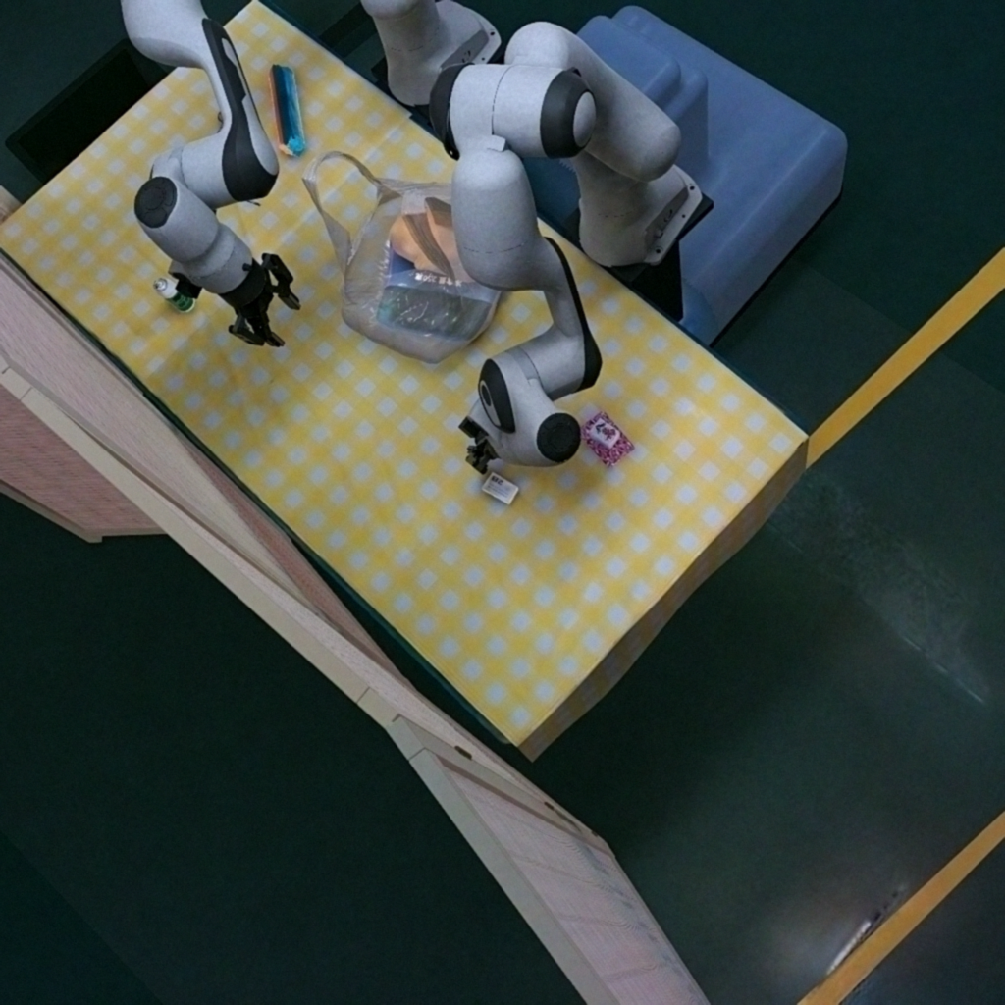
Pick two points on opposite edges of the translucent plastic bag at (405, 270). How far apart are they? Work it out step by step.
Real size ~ 35.7 cm
Edges: (352, 156), (446, 358)
Size in the image = sqrt((446 - 352)**2 + (358 - 156)**2) = 223 px
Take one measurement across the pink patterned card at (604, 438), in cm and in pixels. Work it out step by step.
Real size ~ 8.8 cm
Edges: (589, 420), (622, 459)
Size in the image = sqrt((622 - 589)**2 + (459 - 420)**2) = 51 px
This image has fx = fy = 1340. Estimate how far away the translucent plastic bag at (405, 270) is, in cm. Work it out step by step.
Depth = focal length * real size / size in the image = 1340 * 35.7 / 223 = 214.5 cm
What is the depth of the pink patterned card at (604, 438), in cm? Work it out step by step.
Depth = focal length * real size / size in the image = 1340 * 8.8 / 51 = 231.2 cm
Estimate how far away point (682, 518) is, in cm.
215.0
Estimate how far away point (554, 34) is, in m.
1.726
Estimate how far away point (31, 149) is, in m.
3.284
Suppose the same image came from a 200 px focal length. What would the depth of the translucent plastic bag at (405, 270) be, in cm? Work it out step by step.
Depth = focal length * real size / size in the image = 200 * 35.7 / 223 = 32.0 cm
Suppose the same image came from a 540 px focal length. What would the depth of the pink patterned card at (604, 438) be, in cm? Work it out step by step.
Depth = focal length * real size / size in the image = 540 * 8.8 / 51 = 93.2 cm
